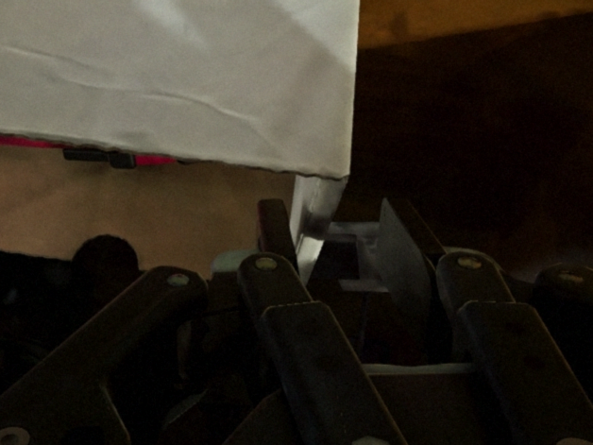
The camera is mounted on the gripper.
### Which is the shorter reach from the fingertips, the point at (47,297) or the point at (490,231)?
the point at (490,231)

### How far ahead of the fingertips, in the direction they point, is the point at (563,151) (inches)?
3.3 in

### left or right to line up w/ the point at (563,151)?
right

